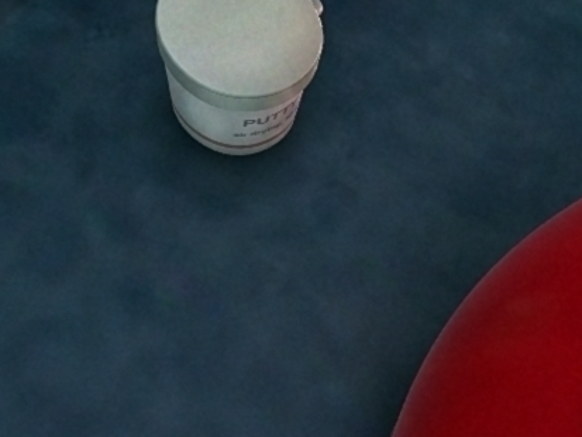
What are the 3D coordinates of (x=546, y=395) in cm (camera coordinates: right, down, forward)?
(4.3, 2.9, 8.8)

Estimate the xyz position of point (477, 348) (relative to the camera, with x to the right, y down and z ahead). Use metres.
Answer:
(0.038, 0.027, 0.110)

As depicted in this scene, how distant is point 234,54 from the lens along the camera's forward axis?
0.174 meters

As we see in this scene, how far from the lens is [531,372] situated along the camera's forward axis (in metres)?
0.093

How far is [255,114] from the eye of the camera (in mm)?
184

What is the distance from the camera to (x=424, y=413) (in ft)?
0.373

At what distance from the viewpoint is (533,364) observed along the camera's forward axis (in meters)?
0.094

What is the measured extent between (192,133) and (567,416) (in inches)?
6.39

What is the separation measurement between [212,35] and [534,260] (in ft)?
0.393

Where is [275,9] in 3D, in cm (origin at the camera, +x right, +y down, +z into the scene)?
(-0.5, -7.1, 18.3)

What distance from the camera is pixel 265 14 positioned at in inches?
7.16

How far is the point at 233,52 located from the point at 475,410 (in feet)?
0.421

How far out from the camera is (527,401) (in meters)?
0.090

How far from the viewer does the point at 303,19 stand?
7.23 inches

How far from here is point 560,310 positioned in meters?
0.098
